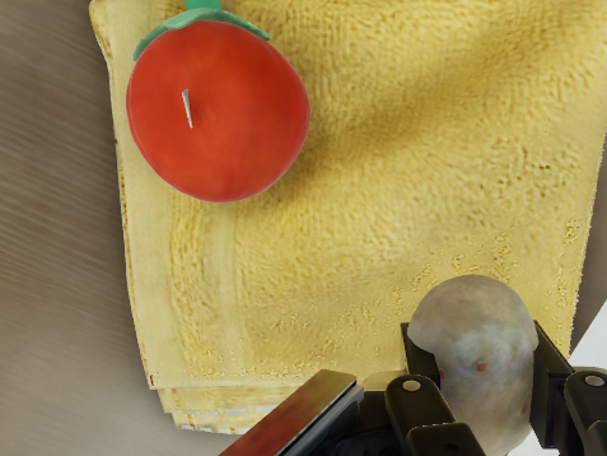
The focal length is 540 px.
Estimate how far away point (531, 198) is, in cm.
18.2
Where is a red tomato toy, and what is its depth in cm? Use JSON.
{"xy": [199, 92], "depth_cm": 13.8}
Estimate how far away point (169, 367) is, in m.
0.219
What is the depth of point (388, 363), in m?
0.219
